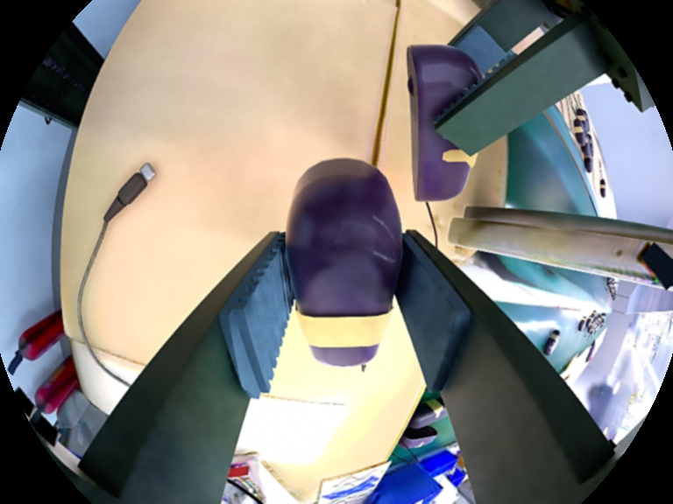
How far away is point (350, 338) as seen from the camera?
0.274ft

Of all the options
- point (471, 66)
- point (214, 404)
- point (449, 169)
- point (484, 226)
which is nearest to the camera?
point (214, 404)

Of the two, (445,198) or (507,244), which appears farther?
(507,244)

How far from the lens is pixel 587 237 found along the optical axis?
0.351 ft

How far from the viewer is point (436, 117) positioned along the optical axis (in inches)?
3.27

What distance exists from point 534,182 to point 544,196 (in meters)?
0.077

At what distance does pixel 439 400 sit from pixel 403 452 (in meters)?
0.180

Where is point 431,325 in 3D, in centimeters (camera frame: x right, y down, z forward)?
(2.0, 1.5, 4.7)

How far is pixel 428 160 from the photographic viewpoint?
10.8cm

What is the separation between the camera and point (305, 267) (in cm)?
6.0

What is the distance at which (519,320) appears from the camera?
1.507ft

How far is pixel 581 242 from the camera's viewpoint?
11.2 cm

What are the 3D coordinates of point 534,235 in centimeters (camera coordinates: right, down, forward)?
(16.3, -1.3, 15.2)

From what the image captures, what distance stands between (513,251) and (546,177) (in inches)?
19.41

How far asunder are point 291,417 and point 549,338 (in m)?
0.911

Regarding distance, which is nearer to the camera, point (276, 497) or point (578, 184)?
point (276, 497)

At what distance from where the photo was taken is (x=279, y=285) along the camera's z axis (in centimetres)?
6.3
